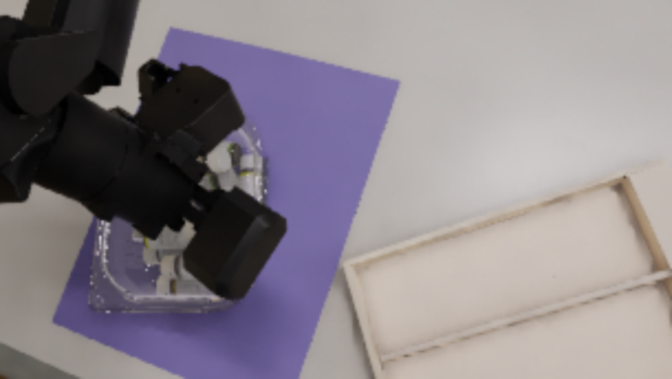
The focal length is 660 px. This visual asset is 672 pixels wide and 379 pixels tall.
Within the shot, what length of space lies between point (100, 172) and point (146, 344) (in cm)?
30.8

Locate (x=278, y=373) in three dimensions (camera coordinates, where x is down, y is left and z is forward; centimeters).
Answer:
(16.6, 5.1, 60.2)

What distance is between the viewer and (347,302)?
23.74 inches

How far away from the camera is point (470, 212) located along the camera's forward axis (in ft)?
1.954

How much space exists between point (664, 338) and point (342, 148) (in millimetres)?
320

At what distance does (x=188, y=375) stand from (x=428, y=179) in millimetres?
287

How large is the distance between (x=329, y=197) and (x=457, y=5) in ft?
0.738

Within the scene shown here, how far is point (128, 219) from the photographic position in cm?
42.3

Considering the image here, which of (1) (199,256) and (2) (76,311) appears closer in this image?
(1) (199,256)

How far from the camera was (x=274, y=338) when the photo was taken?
0.610m

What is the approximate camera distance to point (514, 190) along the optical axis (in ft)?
1.938

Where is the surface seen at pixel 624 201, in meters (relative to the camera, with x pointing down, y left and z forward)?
(0.010, -0.247, 0.566)

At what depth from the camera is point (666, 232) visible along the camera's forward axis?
1.735 ft

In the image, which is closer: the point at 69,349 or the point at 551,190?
the point at 551,190

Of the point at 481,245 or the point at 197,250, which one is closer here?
the point at 197,250

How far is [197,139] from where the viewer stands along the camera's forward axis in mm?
423

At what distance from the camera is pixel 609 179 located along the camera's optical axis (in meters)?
0.548
